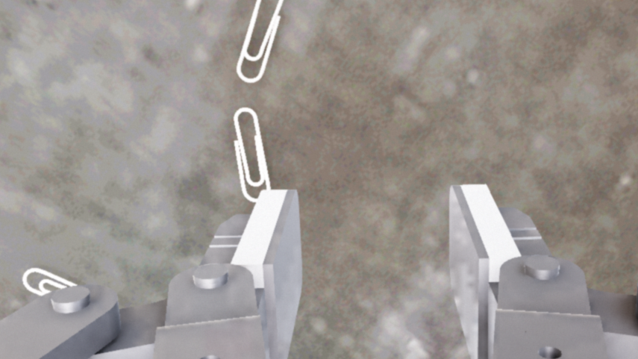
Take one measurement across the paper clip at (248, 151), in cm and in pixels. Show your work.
True span ≈ 2.4 cm
Endpoints: (241, 108), (255, 186)
Apparent span = √((255 − 241)² + (186 − 108)²) = 79 px
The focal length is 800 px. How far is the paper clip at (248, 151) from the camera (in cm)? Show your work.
Distance from the camera = focal length × true span ÷ apparent span = 800 × 2.4 ÷ 79 = 24.3 cm
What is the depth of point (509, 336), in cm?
8.9
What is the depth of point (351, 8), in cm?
22.4
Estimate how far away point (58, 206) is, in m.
0.242
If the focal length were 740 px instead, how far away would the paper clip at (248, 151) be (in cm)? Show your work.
Distance from the camera = focal length × true span ÷ apparent span = 740 × 2.4 ÷ 79 = 22.5 cm
